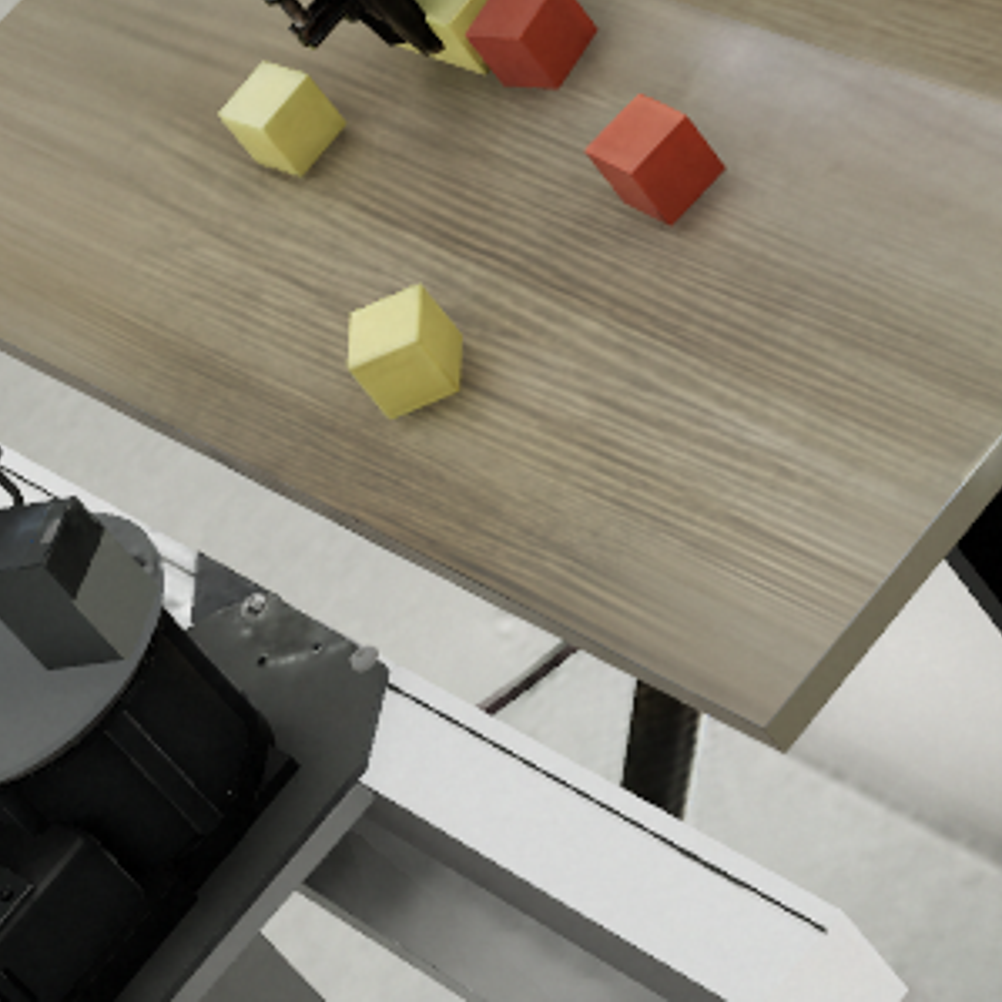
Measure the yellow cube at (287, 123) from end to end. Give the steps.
Physical span ≈ 4.1 cm
Edge pixels: (244, 80), (321, 157)
Span in pixels = √((321 − 244)² + (157 − 80)²) = 109 px
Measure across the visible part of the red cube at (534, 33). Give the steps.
Physical span ≈ 3.9 cm
Edge pixels: (486, 0), (576, 62)
Span in pixels = √((576 − 486)² + (62 − 0)²) = 109 px
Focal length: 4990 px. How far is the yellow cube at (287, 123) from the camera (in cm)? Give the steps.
Depth = focal length × physical span ÷ span in pixels = 4990 × 4.1 ÷ 109 = 187.7 cm
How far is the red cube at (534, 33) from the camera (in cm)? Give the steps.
Depth = focal length × physical span ÷ span in pixels = 4990 × 3.9 ÷ 109 = 178.5 cm
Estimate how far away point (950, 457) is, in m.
1.527
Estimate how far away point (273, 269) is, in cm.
180.5
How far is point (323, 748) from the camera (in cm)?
160.6
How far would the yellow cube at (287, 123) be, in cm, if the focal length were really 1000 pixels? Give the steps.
Depth = focal length × physical span ÷ span in pixels = 1000 × 4.1 ÷ 109 = 37.6 cm
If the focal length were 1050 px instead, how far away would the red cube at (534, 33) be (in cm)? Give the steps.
Depth = focal length × physical span ÷ span in pixels = 1050 × 3.9 ÷ 109 = 37.6 cm
